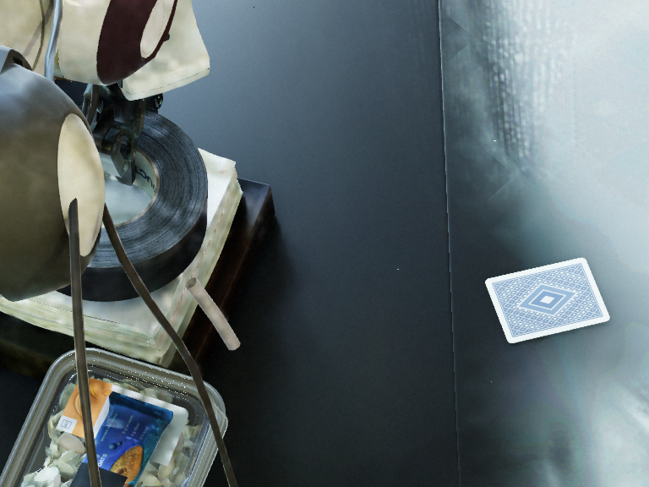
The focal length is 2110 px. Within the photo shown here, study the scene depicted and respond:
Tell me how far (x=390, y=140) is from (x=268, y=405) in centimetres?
28.0

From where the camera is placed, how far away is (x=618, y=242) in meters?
1.77

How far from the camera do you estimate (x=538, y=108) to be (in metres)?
1.84

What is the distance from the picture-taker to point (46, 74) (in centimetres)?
105.6

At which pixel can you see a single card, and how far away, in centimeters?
[564,290], 173.6 centimeters

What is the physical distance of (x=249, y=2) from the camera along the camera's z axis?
189.0cm

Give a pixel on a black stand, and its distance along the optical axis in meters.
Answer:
(256,214), 1.717 meters

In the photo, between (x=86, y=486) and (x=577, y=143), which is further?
(x=577, y=143)

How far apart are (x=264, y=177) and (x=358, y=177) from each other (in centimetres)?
8.0

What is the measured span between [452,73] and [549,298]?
0.793ft

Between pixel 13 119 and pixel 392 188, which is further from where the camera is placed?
pixel 392 188

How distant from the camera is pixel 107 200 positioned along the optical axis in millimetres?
1666

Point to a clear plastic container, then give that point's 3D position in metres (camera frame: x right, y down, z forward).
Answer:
[12,456], at (-0.230, 0.157, 1.553)

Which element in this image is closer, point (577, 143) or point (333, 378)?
point (333, 378)

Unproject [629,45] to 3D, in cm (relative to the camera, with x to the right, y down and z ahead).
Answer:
(27.2, -17.7, 188.2)

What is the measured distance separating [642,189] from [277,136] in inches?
12.42

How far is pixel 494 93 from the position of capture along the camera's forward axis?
6.055ft

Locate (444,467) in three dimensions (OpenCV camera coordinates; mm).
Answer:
(94, 175, 1643)

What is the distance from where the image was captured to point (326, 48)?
186.5 centimetres

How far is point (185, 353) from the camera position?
1.08 metres
